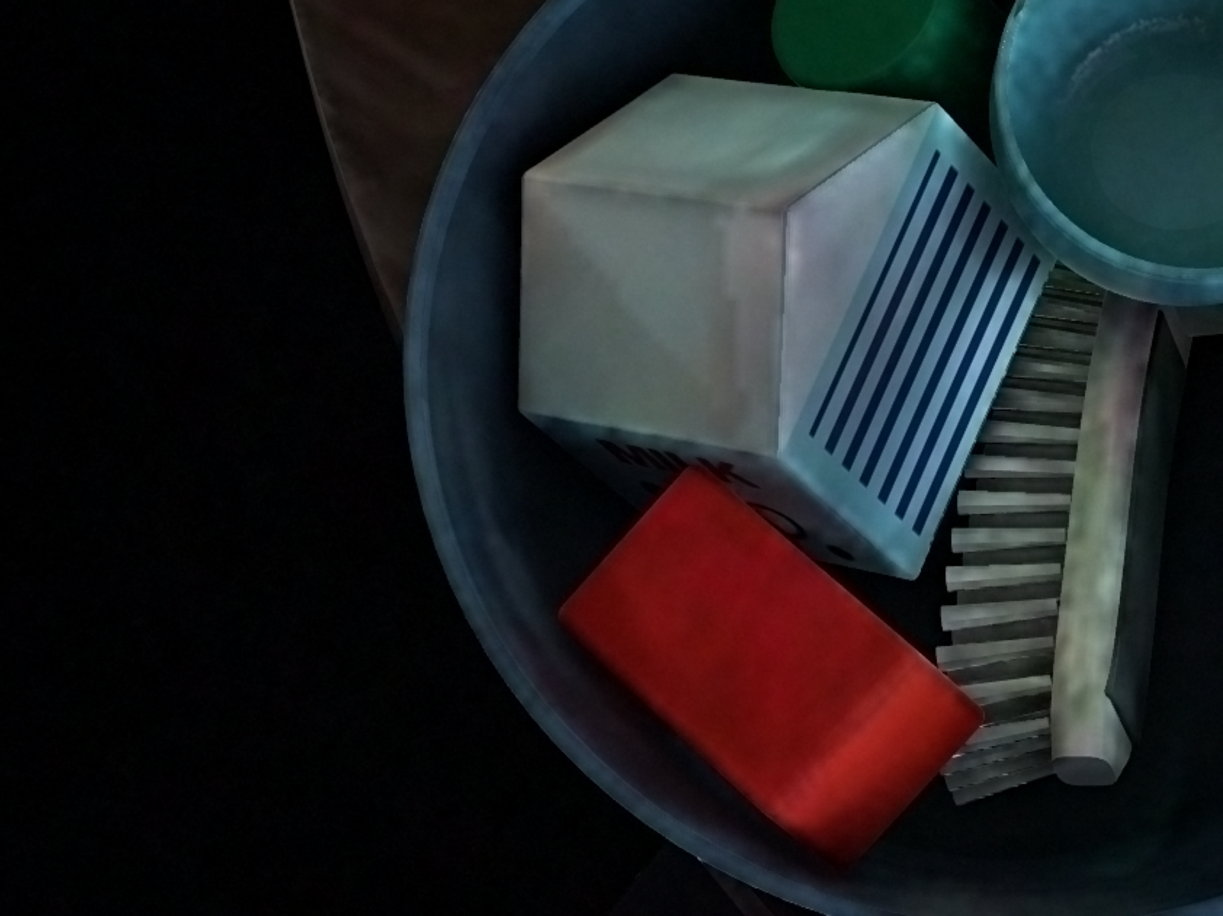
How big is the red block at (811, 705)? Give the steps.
Real size ≈ 5.8 cm
Edges: (623, 537), (915, 798)
Apparent size = sqrt((915 - 623)^2 + (798 - 537)^2) = 392 px
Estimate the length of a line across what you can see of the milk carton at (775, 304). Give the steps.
Real size ≈ 7.7 cm
Edges: (521, 238), (1009, 366)
Apparent size = sqrt((1009 - 521)^2 + (366 - 238)^2) = 505 px
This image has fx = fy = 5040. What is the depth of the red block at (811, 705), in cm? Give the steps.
Distance = focal length * real size / apparent size = 5040 * 5.8 / 392 = 74.6 cm
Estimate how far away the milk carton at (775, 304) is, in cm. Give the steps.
Distance = focal length * real size / apparent size = 5040 * 7.7 / 505 = 76.8 cm
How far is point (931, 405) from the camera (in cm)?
75.2
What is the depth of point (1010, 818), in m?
0.77
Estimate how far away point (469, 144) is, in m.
0.75
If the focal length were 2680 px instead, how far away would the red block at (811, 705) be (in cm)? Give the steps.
Distance = focal length * real size / apparent size = 2680 * 5.8 / 392 = 39.7 cm
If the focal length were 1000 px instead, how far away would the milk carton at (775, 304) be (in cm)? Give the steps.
Distance = focal length * real size / apparent size = 1000 * 7.7 / 505 = 15.2 cm
